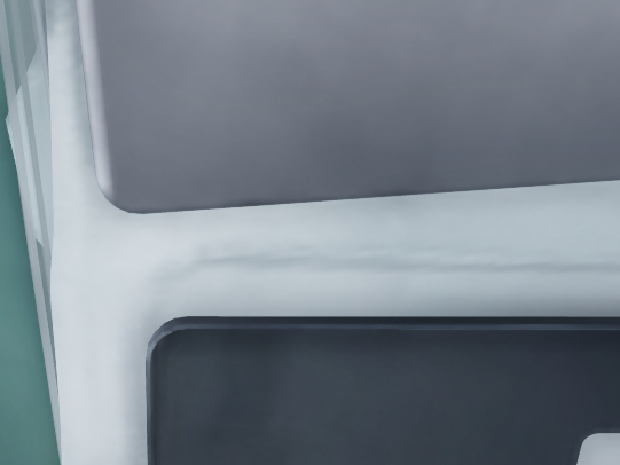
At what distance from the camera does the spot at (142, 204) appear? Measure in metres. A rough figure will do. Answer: Around 0.10 metres.
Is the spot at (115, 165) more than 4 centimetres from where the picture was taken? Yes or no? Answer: Yes
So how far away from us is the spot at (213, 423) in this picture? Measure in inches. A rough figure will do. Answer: I'd estimate 5 inches.
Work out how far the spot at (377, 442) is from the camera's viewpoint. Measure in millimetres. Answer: That's 142 millimetres.
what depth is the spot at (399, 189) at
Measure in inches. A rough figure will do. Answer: The camera is 5 inches from the spot at (399, 189).
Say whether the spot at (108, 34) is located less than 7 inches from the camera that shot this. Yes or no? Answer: Yes
